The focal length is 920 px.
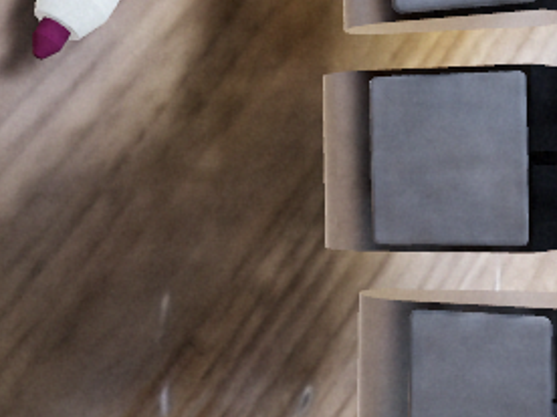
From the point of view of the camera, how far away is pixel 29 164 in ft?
0.500

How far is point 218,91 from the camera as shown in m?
0.175

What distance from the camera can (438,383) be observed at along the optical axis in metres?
0.140

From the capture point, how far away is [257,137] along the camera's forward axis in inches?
7.18

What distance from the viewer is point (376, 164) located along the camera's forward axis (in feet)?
0.474

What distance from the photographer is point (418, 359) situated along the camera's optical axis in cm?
14.1

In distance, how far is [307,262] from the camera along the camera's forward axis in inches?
7.68

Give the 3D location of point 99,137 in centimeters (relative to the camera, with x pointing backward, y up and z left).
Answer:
(-16.0, 1.2, 3.2)

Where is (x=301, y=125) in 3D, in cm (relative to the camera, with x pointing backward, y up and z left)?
(-18.9, 1.7, -0.5)

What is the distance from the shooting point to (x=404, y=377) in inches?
5.66

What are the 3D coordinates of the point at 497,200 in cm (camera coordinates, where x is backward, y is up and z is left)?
(-14.1, 0.1, -3.2)

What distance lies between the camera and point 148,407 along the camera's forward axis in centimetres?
17.4

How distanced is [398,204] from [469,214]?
0.010 m
